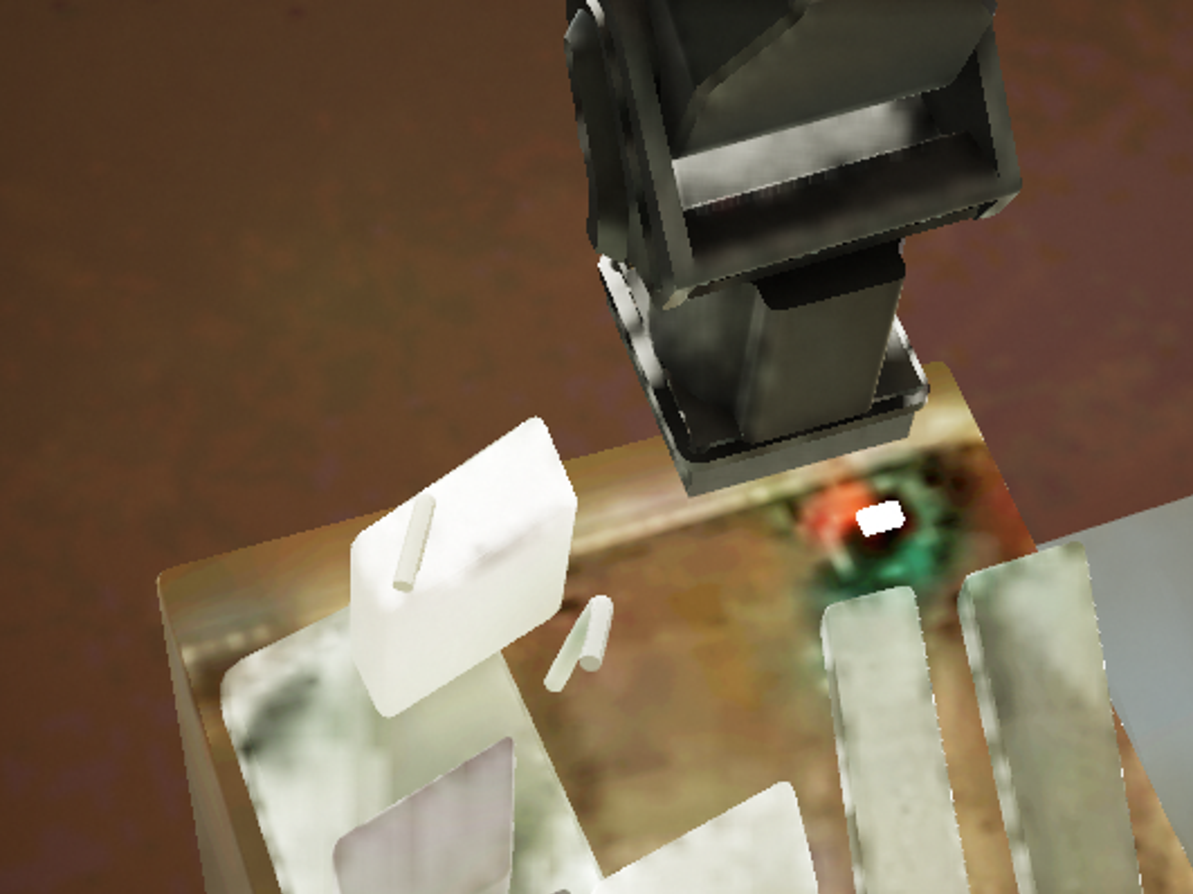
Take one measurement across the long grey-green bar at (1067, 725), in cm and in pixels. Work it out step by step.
Physical span ≈ 4.0 cm
Opposite edges: (986, 740), (1114, 718)
Span in the image = √((1114 - 986)² + (740 - 718)²) = 130 px
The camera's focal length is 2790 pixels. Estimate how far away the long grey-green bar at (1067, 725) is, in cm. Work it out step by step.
Distance from the camera = focal length · physical span / span in the image = 2790 · 4.0 / 130 = 85.8 cm
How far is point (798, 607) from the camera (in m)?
0.892
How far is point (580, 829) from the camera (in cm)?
81.9
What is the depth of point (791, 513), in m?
0.910
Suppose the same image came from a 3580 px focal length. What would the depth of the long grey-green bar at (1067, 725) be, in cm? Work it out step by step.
Distance from the camera = focal length · physical span / span in the image = 3580 · 4.0 / 130 = 110.2 cm
